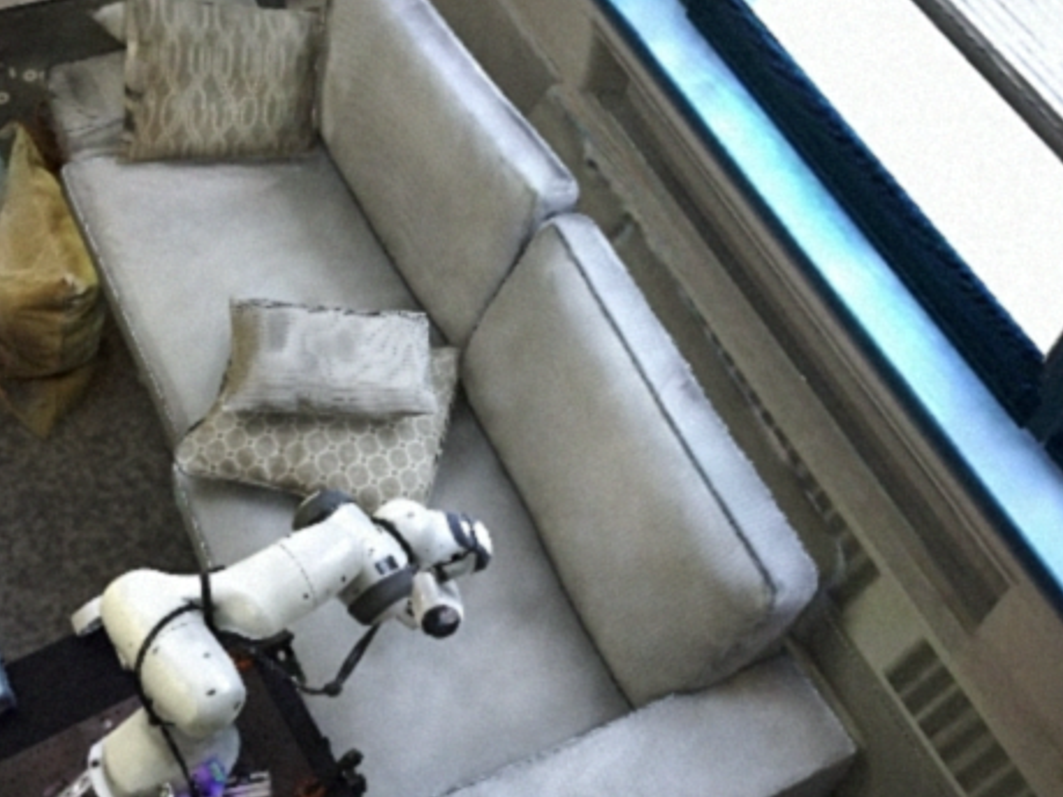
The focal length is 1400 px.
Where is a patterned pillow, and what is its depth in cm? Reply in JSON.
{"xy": [223, 107], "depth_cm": 326.3}
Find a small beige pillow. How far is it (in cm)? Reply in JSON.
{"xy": [297, 341], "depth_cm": 274.6}
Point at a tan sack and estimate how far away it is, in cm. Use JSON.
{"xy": [28, 325], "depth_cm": 319.7}
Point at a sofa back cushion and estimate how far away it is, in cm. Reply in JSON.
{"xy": [617, 480], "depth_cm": 262.8}
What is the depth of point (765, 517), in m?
2.474
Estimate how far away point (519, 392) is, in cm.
283.9
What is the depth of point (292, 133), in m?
3.371
